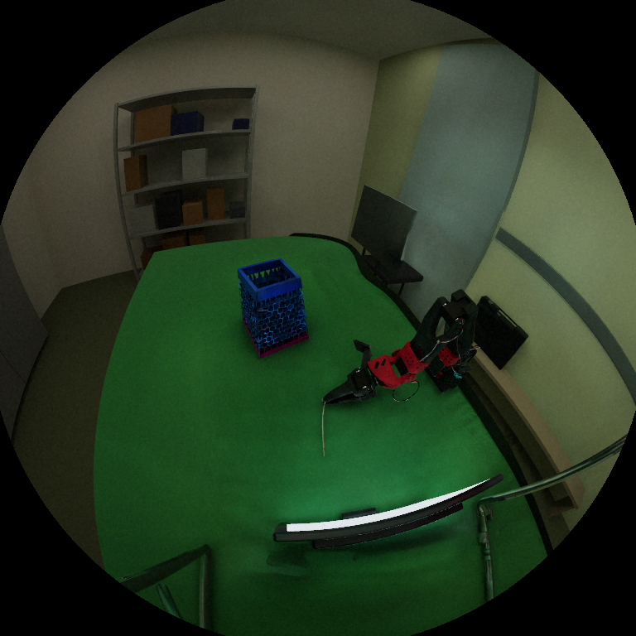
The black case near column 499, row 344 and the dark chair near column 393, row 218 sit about 1113 mm from each other.
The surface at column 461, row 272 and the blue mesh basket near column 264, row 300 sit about 1609 mm from each other.
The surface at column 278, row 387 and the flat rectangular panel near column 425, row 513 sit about 348 mm from each other.
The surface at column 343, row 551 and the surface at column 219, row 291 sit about 704 mm from each other.
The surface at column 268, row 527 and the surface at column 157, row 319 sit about 563 mm from each other.
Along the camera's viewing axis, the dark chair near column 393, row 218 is 1431 mm out.
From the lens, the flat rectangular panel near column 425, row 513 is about 137 mm away.
